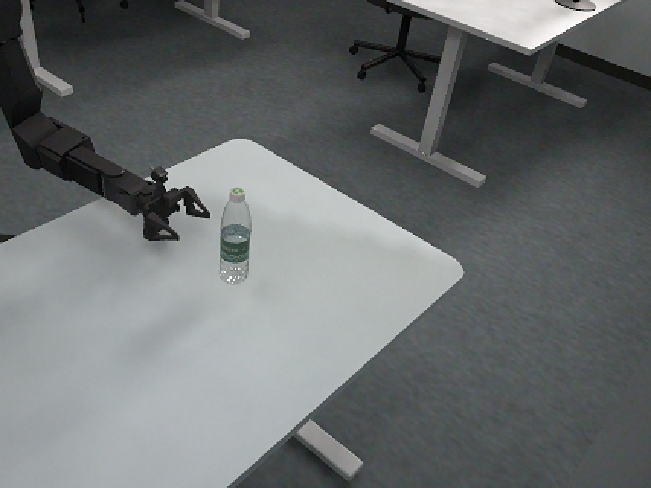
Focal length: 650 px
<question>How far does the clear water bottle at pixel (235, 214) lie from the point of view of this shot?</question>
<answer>~1.28 metres</answer>
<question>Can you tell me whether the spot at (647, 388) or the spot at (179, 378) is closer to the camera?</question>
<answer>The spot at (179, 378)</answer>
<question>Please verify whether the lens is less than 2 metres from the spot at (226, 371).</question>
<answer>Yes</answer>
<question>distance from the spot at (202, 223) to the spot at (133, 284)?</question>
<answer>~0.25 metres</answer>
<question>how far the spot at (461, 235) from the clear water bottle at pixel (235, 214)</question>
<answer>~1.73 metres</answer>
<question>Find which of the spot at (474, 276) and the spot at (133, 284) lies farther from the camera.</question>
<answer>The spot at (474, 276)</answer>
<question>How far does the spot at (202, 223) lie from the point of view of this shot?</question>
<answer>~1.54 metres</answer>
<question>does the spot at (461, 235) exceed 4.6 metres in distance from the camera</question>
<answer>No</answer>
